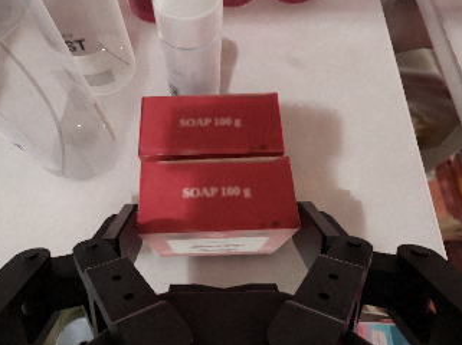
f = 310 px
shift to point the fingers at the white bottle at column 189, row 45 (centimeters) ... 1.4 to the left / 8.2 up
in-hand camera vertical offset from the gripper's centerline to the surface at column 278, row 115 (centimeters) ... 4.9 up
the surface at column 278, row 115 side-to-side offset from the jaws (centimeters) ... 3.1 to the right
